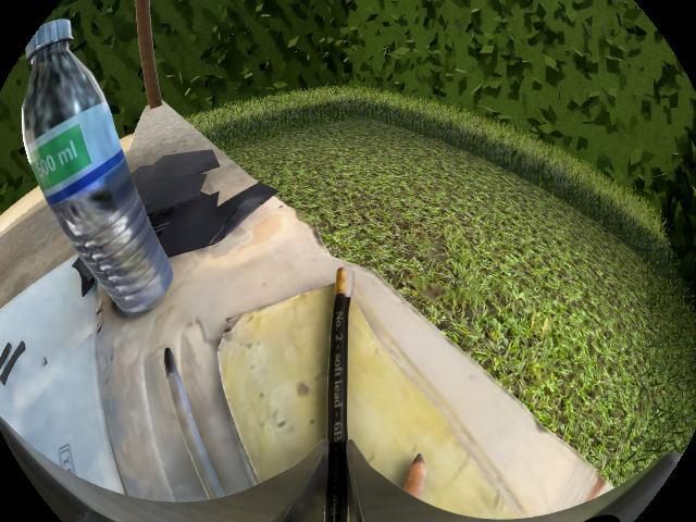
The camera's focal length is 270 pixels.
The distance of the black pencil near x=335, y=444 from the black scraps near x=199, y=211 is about 24 cm.
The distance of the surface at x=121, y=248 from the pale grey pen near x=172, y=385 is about 9 cm.
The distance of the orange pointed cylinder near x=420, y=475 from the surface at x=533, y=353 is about 115 cm.
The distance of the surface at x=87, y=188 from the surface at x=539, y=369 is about 129 cm.
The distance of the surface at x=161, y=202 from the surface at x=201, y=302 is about 11 cm.
